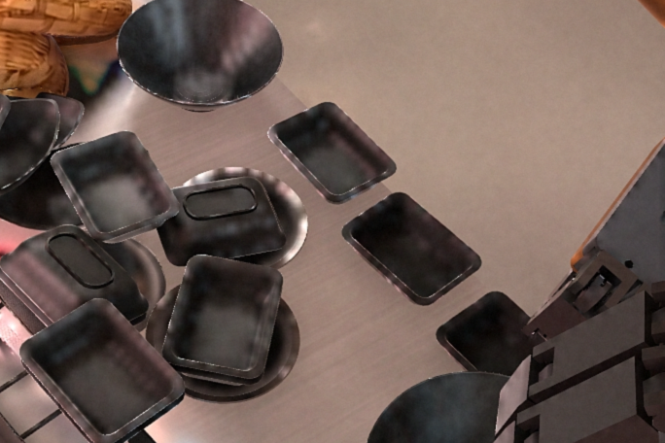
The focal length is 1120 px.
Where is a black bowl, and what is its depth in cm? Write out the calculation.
Position in the image: (230, 45)
Edge pixels: (116, 52), (283, 52)
Apparent size = 283 - 116 = 167 px
True size ~ 13.6 cm
Depth = focal length * true size / apparent size = 1120 * 13.6 / 167 = 91.2 cm
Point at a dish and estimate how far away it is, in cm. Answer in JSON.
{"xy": [329, 130], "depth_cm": 92.0}
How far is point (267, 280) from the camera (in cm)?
78.5
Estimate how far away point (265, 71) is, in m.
0.918
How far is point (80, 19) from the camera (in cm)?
90.6
